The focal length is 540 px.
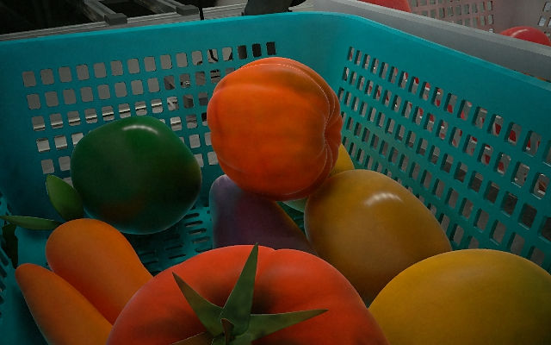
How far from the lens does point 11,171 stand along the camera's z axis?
0.326 metres

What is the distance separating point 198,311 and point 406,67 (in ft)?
0.693

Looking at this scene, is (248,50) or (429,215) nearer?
(429,215)

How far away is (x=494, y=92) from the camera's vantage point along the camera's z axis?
0.769 feet

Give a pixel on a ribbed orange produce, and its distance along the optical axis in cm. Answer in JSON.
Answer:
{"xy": [265, 123], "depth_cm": 24.4}

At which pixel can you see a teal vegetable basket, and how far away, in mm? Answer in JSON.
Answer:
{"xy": [289, 31], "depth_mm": 372}

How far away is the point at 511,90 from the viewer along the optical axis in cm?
22.6

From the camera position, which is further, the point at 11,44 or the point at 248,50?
the point at 248,50

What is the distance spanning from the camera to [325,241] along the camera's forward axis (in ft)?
0.805

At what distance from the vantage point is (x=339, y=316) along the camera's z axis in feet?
0.414

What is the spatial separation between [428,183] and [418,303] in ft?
0.707

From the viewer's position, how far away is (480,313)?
0.165 metres

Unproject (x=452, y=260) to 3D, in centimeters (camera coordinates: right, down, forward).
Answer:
(6.0, 3.0, 18.5)

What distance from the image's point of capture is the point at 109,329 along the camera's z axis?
0.700ft

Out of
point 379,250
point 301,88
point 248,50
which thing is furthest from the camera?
point 248,50

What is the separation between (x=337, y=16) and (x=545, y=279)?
23.5 centimetres

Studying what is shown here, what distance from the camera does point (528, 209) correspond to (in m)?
0.343

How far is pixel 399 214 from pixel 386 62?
0.111 metres

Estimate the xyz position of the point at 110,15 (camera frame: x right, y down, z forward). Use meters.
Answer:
(-0.287, -0.272, 0.946)

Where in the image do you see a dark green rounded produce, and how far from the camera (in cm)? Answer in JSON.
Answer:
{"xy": [130, 166], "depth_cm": 28.3}
